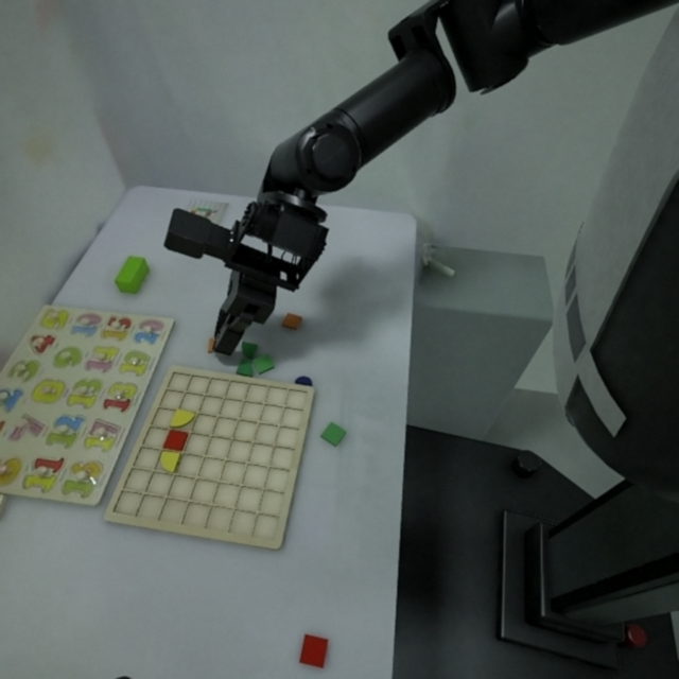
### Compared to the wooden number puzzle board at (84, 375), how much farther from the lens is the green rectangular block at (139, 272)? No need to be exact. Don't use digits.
twelve centimetres

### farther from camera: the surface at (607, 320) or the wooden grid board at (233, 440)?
the wooden grid board at (233, 440)

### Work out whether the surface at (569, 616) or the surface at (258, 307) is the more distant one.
the surface at (569, 616)

